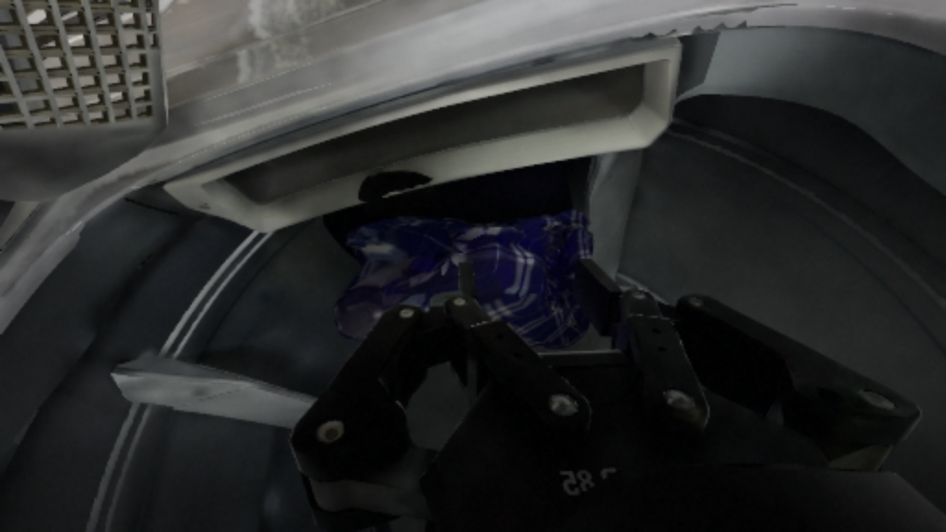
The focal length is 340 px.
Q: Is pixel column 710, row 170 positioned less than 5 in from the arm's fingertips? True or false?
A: false
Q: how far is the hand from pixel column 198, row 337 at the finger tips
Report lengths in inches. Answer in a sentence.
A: Measured from the fingertips, pixel column 198, row 337 is 15.8 in away.
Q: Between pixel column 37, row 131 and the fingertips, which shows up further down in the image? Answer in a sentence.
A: The fingertips are further down in the image.
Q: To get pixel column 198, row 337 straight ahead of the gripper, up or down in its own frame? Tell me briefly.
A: Move the gripper down.
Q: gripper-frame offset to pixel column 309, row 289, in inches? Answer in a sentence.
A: Expressed in the hand's own frame, the displacement to pixel column 309, row 289 is 9.8 in to the left, 6.2 in down and 12.2 in forward.
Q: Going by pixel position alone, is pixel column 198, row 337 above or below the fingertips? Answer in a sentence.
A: Pixel column 198, row 337 appears below the fingertips in the 2D image.
